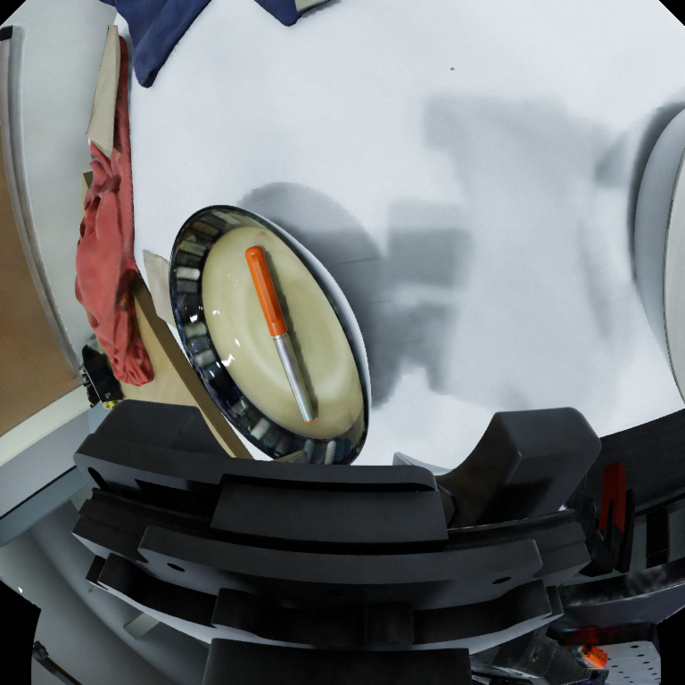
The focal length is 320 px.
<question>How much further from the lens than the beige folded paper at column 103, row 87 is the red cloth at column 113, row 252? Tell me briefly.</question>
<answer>Estimated 151 mm.</answer>
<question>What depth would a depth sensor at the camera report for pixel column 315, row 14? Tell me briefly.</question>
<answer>Depth: 124 mm.</answer>
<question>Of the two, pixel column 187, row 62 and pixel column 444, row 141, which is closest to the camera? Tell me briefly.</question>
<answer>Closer: pixel column 444, row 141</answer>
